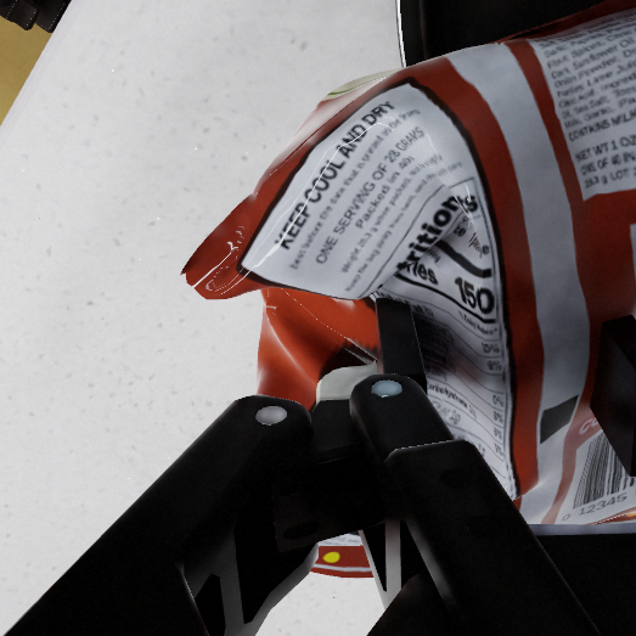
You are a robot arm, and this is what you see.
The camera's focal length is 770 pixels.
**Question:** What depth does the camera see pixel x=198, y=274 at?
**Answer:** 0.156 metres

**Question:** Pixel x=493, y=580 — depth?
**Answer:** 0.079 metres

**Question:** Compute the norm of the vector from pixel x=376, y=28 to pixel x=84, y=134.
**Answer:** 0.119 metres

**Question:** I need to know: is pixel x=292, y=516 over 0.09 metres from the camera? (Y/N)
**Answer:** Y

